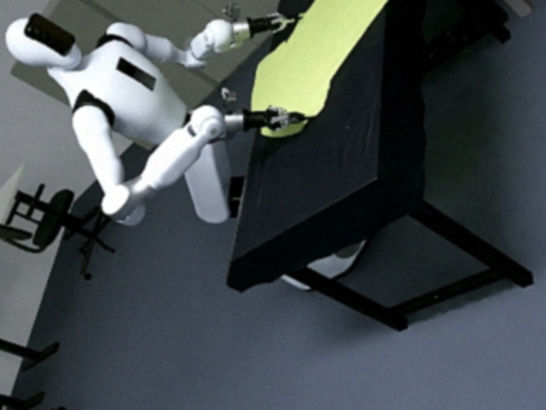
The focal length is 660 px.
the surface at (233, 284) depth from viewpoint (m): 2.09
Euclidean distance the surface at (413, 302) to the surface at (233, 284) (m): 0.60
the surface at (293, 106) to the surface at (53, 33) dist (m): 0.79
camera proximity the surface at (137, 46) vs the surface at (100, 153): surface at (100, 153)
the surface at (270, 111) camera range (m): 1.98
